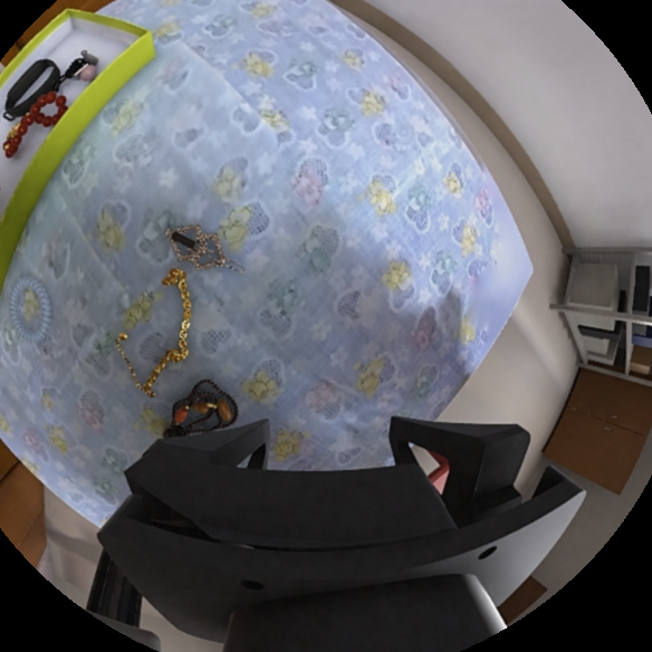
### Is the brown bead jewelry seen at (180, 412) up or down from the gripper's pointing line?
Down.

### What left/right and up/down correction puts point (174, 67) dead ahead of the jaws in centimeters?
Left by 12.4 centimetres, up by 25.9 centimetres.

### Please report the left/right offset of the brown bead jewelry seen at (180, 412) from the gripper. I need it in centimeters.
Left by 10.3 centimetres.

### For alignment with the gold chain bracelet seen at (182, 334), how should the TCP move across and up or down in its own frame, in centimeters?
Left by 9.8 centimetres, up by 4.1 centimetres.

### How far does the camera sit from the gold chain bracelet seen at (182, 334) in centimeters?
16.8 centimetres.

